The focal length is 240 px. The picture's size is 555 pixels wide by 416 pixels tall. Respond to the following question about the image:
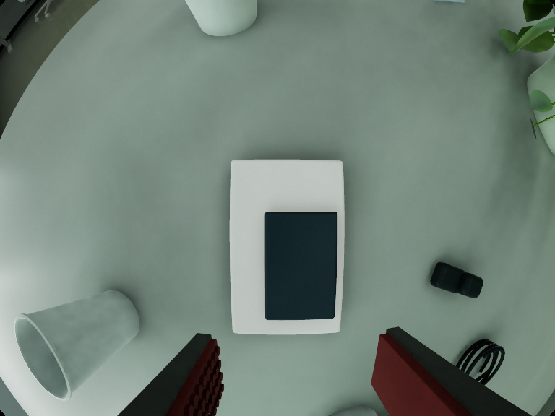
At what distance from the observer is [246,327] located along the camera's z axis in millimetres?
128

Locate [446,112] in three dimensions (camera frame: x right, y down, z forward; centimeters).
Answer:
(15.0, -8.5, 16.0)

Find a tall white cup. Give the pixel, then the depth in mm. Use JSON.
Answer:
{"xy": [101, 321], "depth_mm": 110}

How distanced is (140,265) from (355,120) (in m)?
0.19

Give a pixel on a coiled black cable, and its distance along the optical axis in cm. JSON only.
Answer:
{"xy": [493, 346], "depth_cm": 12.8}

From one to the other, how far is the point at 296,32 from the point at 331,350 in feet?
0.85

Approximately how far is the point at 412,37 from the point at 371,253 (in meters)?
0.21

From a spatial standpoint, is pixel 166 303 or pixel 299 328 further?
pixel 166 303

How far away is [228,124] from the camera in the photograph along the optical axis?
160 mm

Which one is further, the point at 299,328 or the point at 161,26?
the point at 161,26

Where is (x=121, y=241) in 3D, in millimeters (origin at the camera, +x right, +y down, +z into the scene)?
(-123, 26, 156)

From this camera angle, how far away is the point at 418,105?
161 millimetres

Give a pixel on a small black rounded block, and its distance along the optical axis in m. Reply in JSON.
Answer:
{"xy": [449, 276], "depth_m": 0.139}

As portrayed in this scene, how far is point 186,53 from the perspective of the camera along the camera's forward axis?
16.5 centimetres

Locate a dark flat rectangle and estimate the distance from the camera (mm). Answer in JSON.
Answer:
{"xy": [313, 289], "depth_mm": 124}

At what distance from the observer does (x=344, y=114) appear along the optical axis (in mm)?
160

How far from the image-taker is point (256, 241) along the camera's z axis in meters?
0.13

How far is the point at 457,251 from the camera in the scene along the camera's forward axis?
0.15 metres

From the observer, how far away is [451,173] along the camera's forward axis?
157 mm

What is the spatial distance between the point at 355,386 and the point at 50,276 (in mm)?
307
